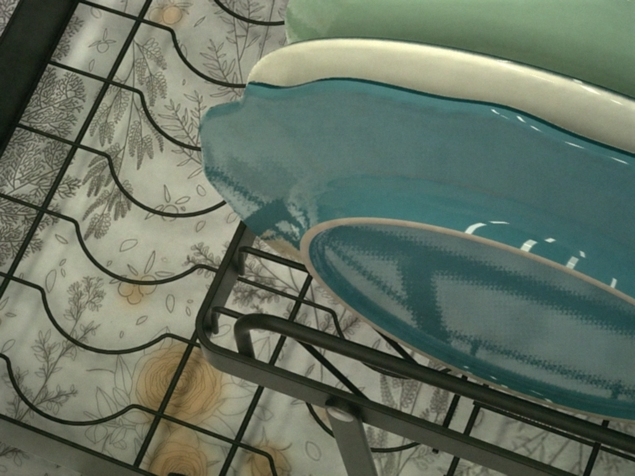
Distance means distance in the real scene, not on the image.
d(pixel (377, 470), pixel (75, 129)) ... 0.224 m
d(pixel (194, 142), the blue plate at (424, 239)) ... 0.417 m
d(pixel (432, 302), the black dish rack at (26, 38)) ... 0.382 m
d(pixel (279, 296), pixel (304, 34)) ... 0.330 m
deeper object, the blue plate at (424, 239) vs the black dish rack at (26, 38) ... the black dish rack
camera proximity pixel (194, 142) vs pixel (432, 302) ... pixel (432, 302)
